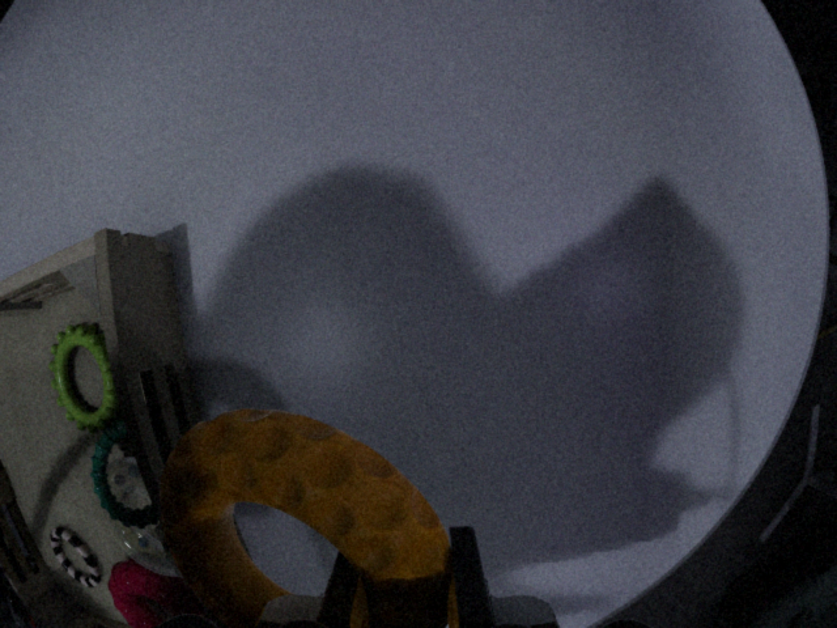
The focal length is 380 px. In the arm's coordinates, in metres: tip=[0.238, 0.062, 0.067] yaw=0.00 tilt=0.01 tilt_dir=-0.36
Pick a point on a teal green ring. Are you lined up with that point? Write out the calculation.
Teal green ring: at (100, 463)
Going straight down, the gripper lands at: (411, 437)
Offset right in the image ≈ -0.178 m
Offset up in the image ≈ -0.022 m
Image right, in the arm's axes = (cos(yaw), sin(yaw)) = (cos(0.00), sin(0.00)) = (1.000, 0.000)
Image up, in the arm's axes = (-sin(yaw), cos(yaw)) = (0.000, 1.000)
Move = offset right × image right + offset up × image up = -0.178 × (1.000, 0.000) + (-0.022) × (0.000, 1.000) = (-0.178, -0.022) m
Target = tip + move = (0.238, 0.062) + (-0.178, -0.022) = (0.060, 0.040) m
Length of the move = √((-0.178)² + (-0.022)²) = 0.179 m
Lined up (within 0.02 m)? 0.179 ≥ 0.02, so no
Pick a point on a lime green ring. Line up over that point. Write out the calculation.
Lime green ring: at (75, 408)
Going straight down, the gripper lands at: (411, 437)
Offset right in the image ≈ -0.210 m
Offset up in the image ≈ 0.003 m
Image right, in the arm's axes = (cos(yaw), sin(yaw)) = (cos(0.00), sin(0.00)) = (1.000, 0.000)
Image up, in the arm's axes = (-sin(yaw), cos(yaw)) = (0.000, 1.000)
Move = offset right × image right + offset up × image up = -0.210 × (1.000, 0.000) + 0.003 × (0.000, 1.000) = (-0.210, 0.003) m
Target = tip + move = (0.238, 0.062) + (-0.210, 0.003) = (0.028, 0.065) m
Length of the move = √((-0.210)² + 0.003²) = 0.210 m
Lined up before moving (within 0.02 m)? 0.210 ≥ 0.02, so no
